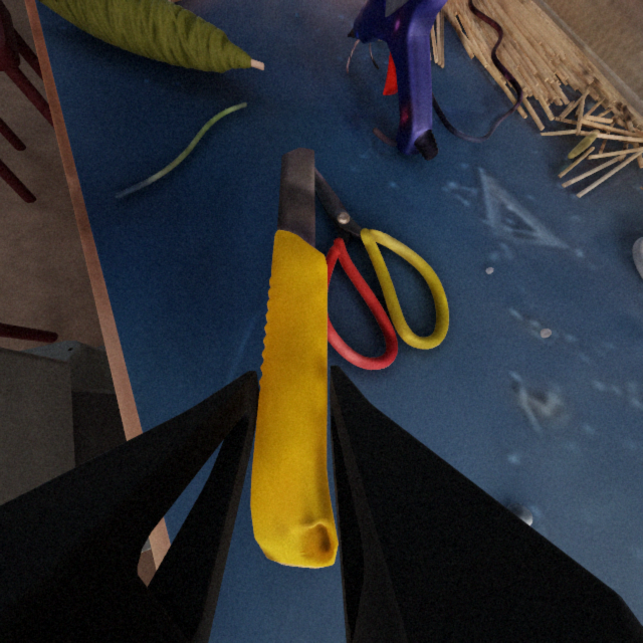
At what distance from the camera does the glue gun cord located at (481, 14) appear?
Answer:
approximately 304 millimeters
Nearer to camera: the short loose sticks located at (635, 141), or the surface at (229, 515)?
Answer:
the surface at (229, 515)
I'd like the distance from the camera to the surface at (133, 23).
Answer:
approximately 181 millimeters
